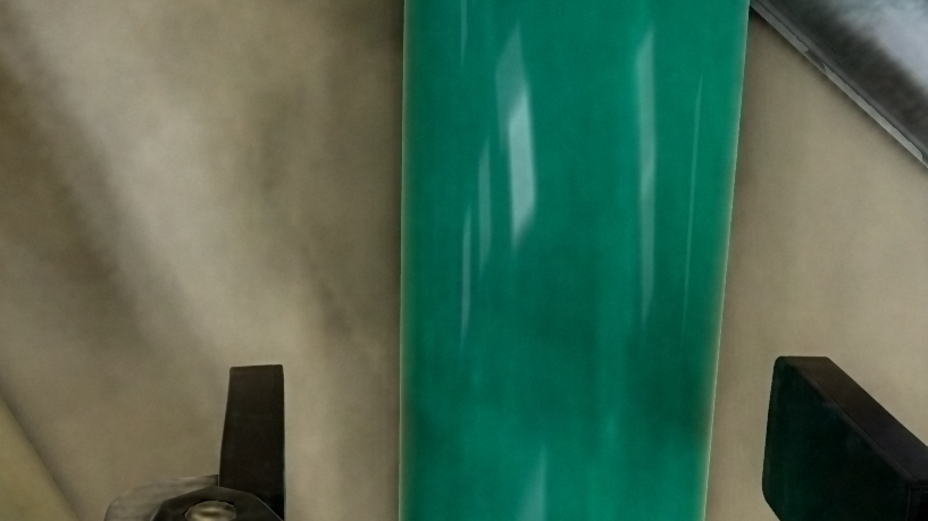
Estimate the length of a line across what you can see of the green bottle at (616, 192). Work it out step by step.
Real span ≈ 4.5 cm
Edge pixels: (402, 189), (733, 194)
Span in pixels = √((733 - 402)² + (194 - 189)²) = 331 px
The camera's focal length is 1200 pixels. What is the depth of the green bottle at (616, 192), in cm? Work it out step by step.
Depth = focal length · real span / span in pixels = 1200 · 4.5 / 331 = 16.3 cm
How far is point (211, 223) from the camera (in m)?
0.189
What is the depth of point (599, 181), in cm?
15.5
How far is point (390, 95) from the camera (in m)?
0.185
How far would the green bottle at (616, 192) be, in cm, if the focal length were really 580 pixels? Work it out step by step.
Depth = focal length · real span / span in pixels = 580 · 4.5 / 331 = 7.9 cm
